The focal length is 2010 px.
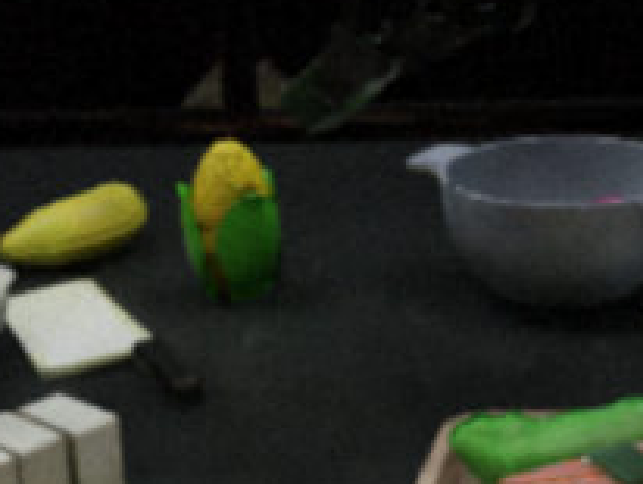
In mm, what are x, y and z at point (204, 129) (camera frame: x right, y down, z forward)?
(-73, -70, 1258)

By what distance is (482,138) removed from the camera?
1.23 metres

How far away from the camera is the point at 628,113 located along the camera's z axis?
1.22 metres

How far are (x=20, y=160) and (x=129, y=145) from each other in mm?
69

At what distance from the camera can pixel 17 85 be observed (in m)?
1.28

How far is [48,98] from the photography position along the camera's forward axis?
4.225ft

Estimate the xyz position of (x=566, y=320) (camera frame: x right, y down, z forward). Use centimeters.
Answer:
(11.4, 3.6, 93.5)

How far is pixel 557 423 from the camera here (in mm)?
751

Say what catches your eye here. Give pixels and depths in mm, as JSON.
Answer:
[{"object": "white sushi slice", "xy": [7, 429], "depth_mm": 748}]

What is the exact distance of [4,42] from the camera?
4.182 feet

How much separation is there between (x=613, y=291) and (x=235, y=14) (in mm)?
387

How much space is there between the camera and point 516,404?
2.769 feet

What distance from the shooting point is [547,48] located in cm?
123.8
